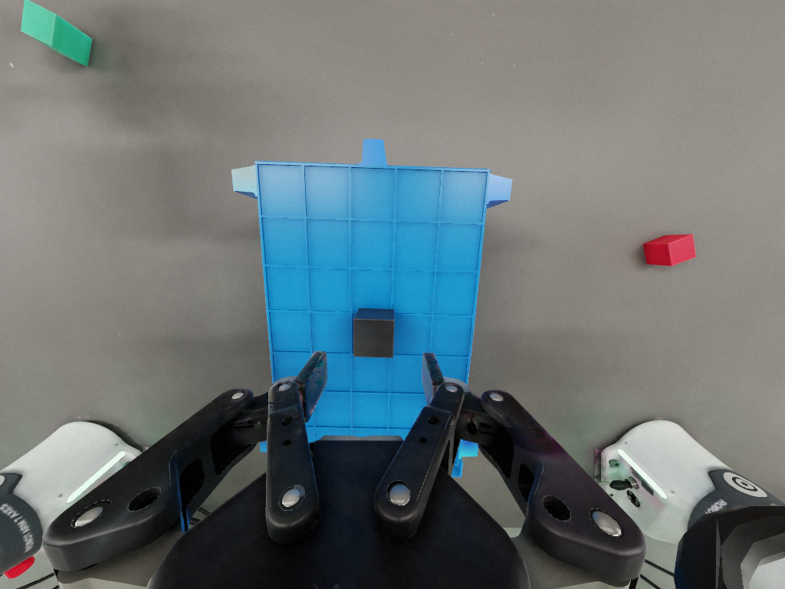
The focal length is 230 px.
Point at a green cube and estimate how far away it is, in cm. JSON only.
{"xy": [56, 34], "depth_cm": 28.2}
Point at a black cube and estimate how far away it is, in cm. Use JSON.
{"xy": [378, 341], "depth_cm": 20.2}
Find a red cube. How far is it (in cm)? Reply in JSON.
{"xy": [679, 246], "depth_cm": 33.5}
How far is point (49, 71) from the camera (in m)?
0.32
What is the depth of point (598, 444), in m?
0.45
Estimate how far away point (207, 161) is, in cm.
34.1
